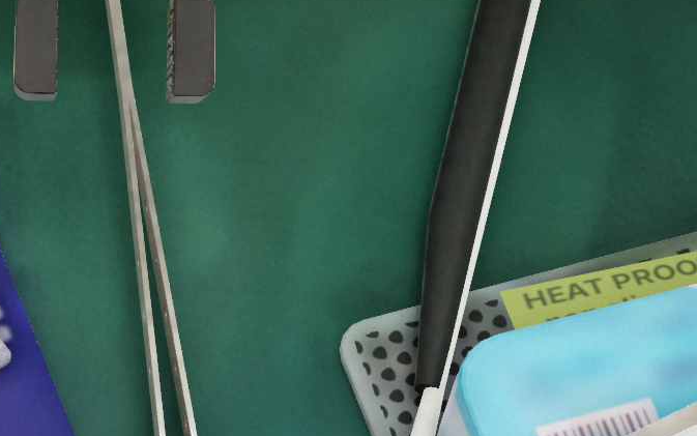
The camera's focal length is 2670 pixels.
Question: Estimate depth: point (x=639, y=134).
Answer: Maybe 580 millimetres.

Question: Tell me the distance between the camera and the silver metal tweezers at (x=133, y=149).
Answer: Estimated at 552 millimetres.

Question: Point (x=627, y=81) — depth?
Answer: Somewhere near 586 millimetres.

